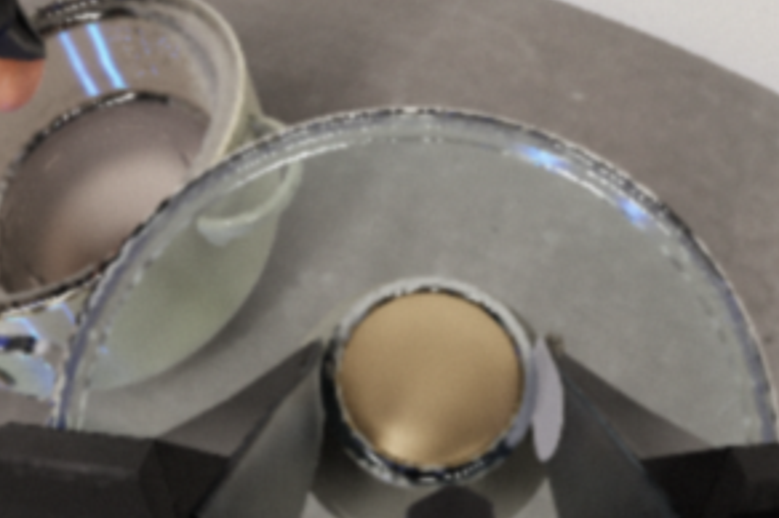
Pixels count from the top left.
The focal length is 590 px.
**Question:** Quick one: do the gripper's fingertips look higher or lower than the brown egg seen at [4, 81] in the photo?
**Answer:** Lower

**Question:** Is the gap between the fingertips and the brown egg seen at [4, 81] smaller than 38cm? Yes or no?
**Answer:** Yes

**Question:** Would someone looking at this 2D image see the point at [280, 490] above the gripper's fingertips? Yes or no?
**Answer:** No

